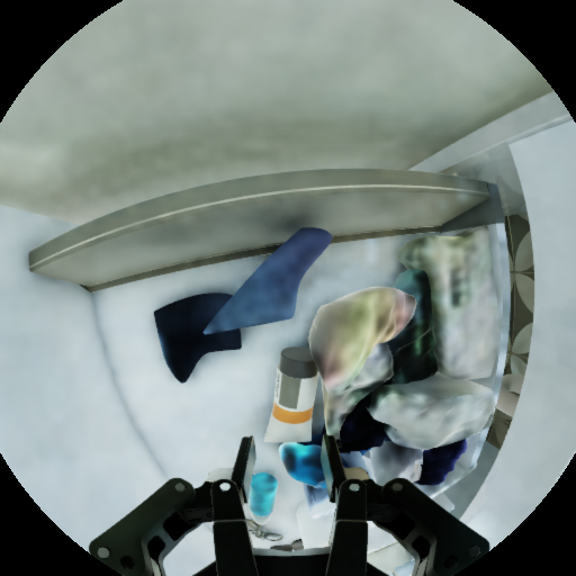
1. What's the range from the camera to the crumpled packet located at (420, 404)?
Its depth is about 0.123 m.
2. Which one is more distant from the lens: the spot at (228, 88) or the spot at (475, 359)?
the spot at (475, 359)
3. What distance separates the spot at (275, 151) from the camera?
The camera is 0.138 m from the spot at (275, 151).
4. the depth at the spot at (435, 162)?
The spot at (435, 162) sits about 0.129 m away.
5. Does the gap between the lens and the spot at (203, 466) exceed 0.09 m? Return a boolean.
true
